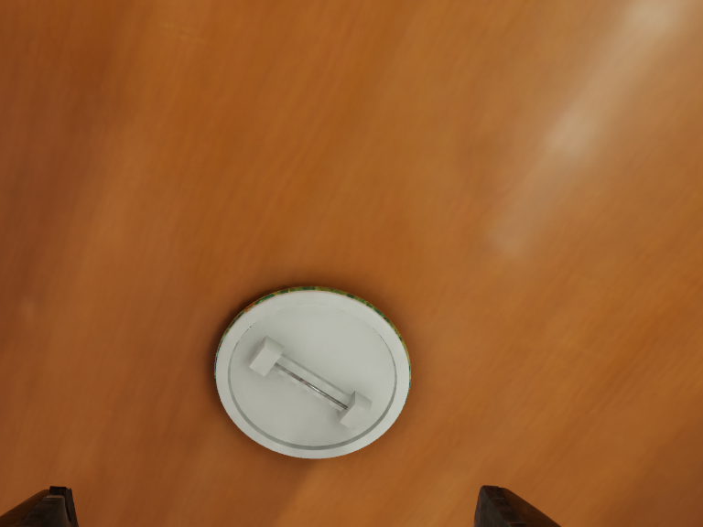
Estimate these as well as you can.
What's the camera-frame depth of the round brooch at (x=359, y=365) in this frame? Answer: Somewhere near 13.1 centimeters.
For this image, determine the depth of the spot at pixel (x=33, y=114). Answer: Roughly 11.3 centimeters from the viewpoint.
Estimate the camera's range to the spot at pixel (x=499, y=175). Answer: 12.1 centimeters.
